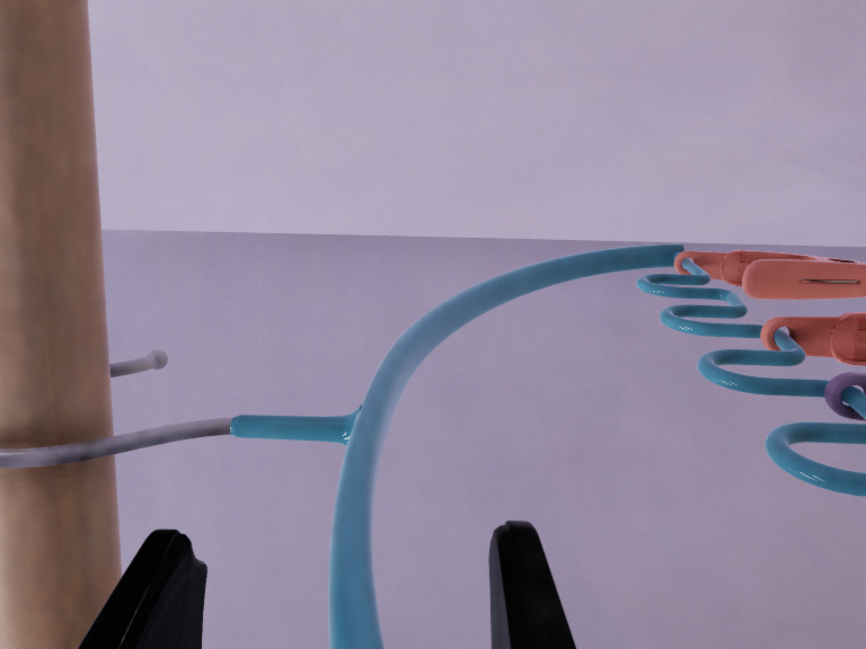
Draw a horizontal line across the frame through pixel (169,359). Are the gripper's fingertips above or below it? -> below
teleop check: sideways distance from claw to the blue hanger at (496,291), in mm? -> 34 mm right
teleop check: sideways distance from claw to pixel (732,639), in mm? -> 180 mm right
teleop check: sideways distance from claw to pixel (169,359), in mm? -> 168 mm left
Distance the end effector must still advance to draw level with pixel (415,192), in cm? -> 35.8 cm
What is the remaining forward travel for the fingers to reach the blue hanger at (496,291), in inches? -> 5.4 in
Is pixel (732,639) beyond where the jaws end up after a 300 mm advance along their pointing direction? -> no
